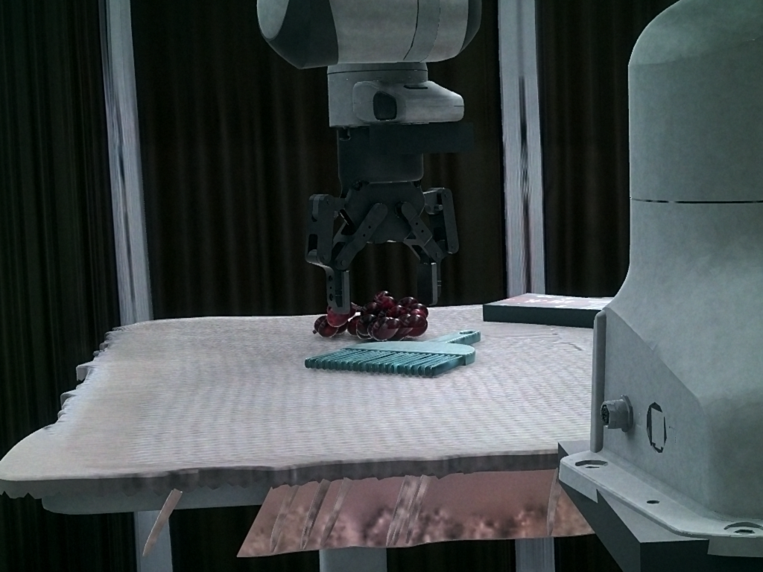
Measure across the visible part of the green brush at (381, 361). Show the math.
Physical span ≈ 12.4 cm
Endpoints: (324, 369), (475, 350)
Span in the image = √((475 − 324)² + (369 − 350)²) = 152 px
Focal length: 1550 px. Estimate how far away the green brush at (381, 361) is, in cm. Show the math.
Distance from the camera = focal length × physical span ÷ span in the image = 1550 × 12.4 ÷ 152 = 126.4 cm
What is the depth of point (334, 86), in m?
1.34
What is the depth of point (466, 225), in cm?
186.2
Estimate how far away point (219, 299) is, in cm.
181.5
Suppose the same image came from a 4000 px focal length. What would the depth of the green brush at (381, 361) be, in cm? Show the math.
Distance from the camera = focal length × physical span ÷ span in the image = 4000 × 12.4 ÷ 152 = 326.3 cm
